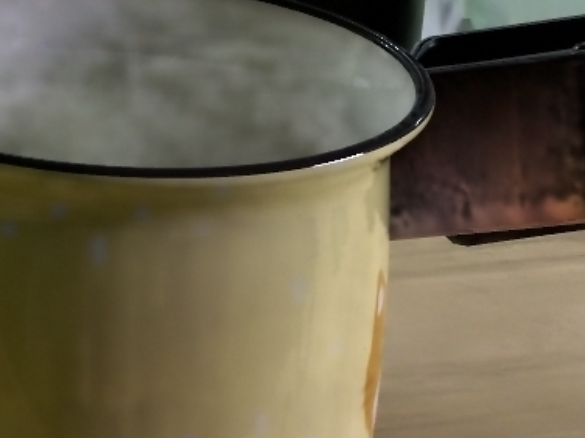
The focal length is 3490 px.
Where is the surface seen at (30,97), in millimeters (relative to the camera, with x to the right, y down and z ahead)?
(-42, -20, 563)

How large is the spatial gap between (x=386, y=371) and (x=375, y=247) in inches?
9.49

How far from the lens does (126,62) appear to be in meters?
0.564

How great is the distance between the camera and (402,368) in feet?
2.490

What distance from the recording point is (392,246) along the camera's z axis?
83.6cm

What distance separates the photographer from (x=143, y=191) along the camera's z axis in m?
0.480

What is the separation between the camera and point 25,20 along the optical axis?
56.0cm

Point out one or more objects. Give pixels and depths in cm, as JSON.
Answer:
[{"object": "yellow enamel cup", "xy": [53, 407], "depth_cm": 49.4}]

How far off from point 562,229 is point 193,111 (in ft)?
0.227

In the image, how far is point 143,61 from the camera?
564 mm

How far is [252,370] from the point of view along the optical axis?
500 millimetres

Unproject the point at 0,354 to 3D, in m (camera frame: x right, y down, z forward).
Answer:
(-0.041, 0.019, 0.493)

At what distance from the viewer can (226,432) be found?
0.501m

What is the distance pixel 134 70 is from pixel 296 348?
7.9cm
